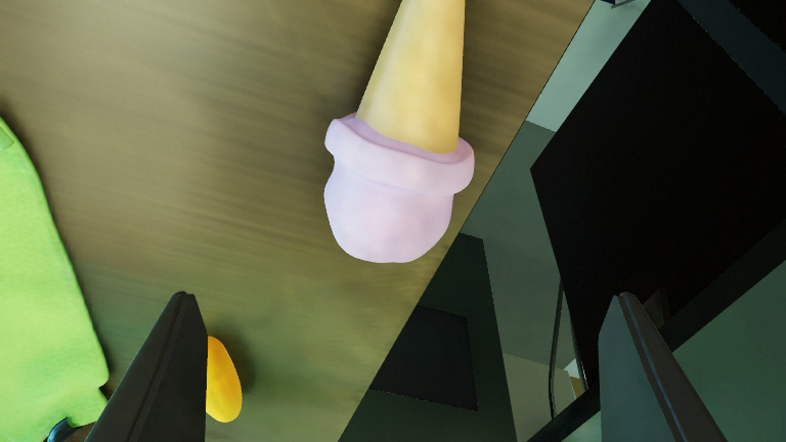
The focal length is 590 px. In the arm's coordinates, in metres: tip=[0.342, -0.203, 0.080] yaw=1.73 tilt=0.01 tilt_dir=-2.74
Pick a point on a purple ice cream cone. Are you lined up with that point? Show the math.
Purple ice cream cone: at (389, 217)
Spot straight below the gripper: (400, 104)
Offset right in the picture: about -0.002 m
Offset up in the picture: about -0.025 m
Picture right, in the arm's axes = (cos(yaw), sin(yaw)) = (cos(1.73), sin(1.73)) = (-0.159, 0.987)
Picture up, in the arm's axes = (-sin(yaw), cos(yaw)) = (-0.987, -0.159)
Move = offset right * picture right + offset up * picture up = -0.002 * (-0.159, 0.987) + (-0.025) * (-0.987, -0.159) = (0.025, 0.002) m
Target = tip + move = (0.342, -0.203) + (0.025, 0.002) = (0.367, -0.201) m
Length of the move = sqrt(0.025^2 + 0.002^2) = 0.025 m
Lined up (within 0.02 m)? 0.025 >= 0.02, so no
